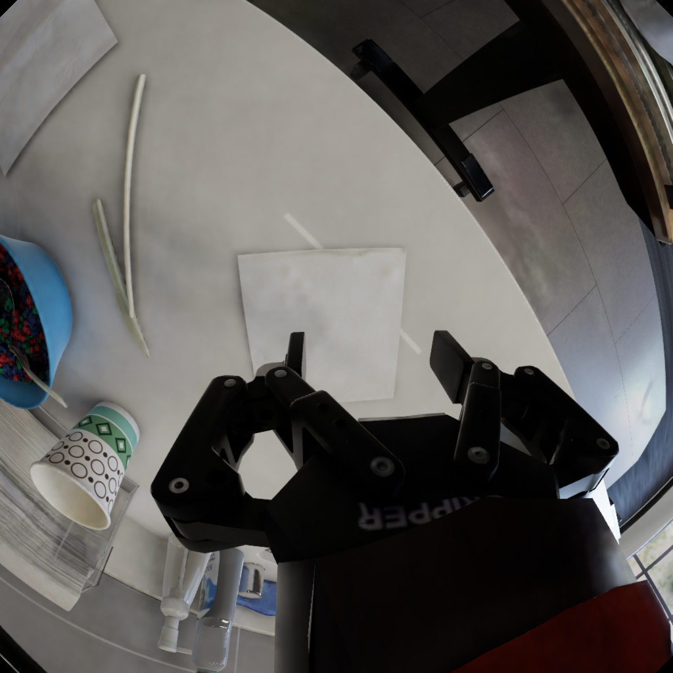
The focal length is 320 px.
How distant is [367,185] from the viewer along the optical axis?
0.210 metres

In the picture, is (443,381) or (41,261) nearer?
(443,381)

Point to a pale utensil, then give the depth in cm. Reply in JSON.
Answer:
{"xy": [103, 229], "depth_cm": 20.2}

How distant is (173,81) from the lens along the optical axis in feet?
0.535

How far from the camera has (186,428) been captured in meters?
0.085

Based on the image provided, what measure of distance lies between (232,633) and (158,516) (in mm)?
243

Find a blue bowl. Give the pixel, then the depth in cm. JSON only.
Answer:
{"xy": [34, 263], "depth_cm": 17.1}

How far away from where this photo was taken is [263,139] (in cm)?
19.2

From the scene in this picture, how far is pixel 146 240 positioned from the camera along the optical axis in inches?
8.40

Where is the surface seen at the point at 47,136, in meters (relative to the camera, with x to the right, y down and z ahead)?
(-0.258, -0.178, 0.160)

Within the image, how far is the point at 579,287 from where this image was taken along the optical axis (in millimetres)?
1180

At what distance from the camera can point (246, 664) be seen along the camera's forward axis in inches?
11.88

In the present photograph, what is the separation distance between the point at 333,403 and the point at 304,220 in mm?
165

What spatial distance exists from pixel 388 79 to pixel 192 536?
984mm

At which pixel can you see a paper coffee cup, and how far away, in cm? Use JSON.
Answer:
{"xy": [66, 484], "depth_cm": 21.4}

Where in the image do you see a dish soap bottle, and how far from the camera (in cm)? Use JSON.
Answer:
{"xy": [211, 608], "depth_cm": 28.9}

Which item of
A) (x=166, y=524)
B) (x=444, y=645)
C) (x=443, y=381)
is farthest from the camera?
(x=166, y=524)

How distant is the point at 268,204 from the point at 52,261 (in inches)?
8.31

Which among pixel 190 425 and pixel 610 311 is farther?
pixel 610 311

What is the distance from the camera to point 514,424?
119mm

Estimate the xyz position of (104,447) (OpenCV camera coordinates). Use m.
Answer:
(-0.209, 0.101, 0.224)
